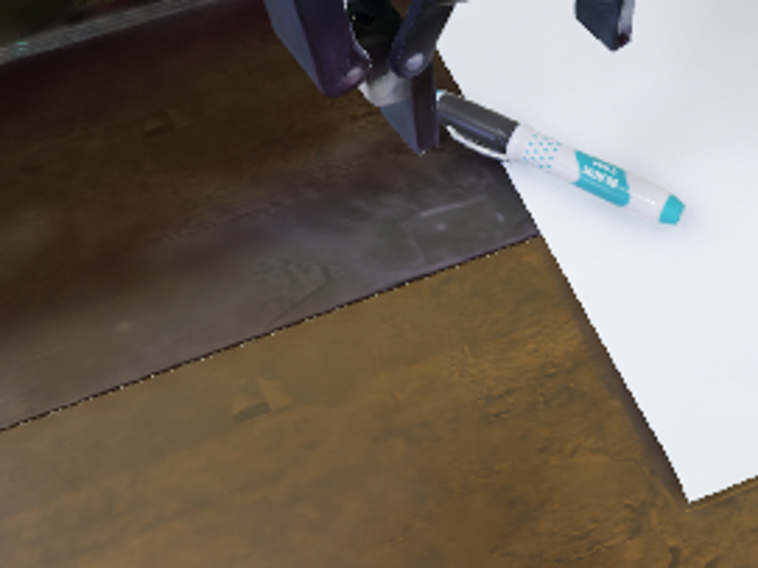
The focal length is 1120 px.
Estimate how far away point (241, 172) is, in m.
0.553
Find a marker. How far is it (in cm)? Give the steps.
Pixel: (602, 174)
Edge pixels: (512, 138), (682, 217)
Size in pixels = sqrt((682 - 512)^2 + (217 - 138)^2) = 187 px
Real size ≈ 8.7 cm
Depth = focal length * real size / size in pixels = 1120 * 8.7 / 187 = 52.1 cm
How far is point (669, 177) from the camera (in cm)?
53.5
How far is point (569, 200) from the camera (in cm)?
52.9
